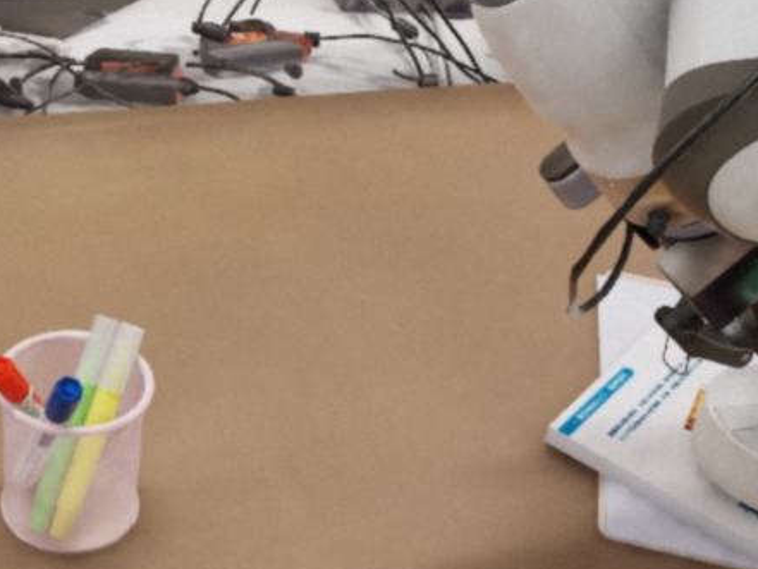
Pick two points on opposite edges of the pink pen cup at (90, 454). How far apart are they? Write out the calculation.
Physical size ≈ 7.7 cm
Edges: (3, 460), (139, 452)
Size in pixels = √((139 - 3)² + (460 - 452)²) = 136 px
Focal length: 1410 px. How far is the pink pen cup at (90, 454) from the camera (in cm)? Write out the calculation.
Distance from the camera = focal length · physical size / size in pixels = 1410 · 7.7 / 136 = 79.8 cm
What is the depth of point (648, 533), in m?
0.86
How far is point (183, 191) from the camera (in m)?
1.15
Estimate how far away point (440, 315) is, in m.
1.04
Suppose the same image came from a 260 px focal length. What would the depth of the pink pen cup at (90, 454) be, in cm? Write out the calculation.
Distance from the camera = focal length · physical size / size in pixels = 260 · 7.7 / 136 = 14.7 cm
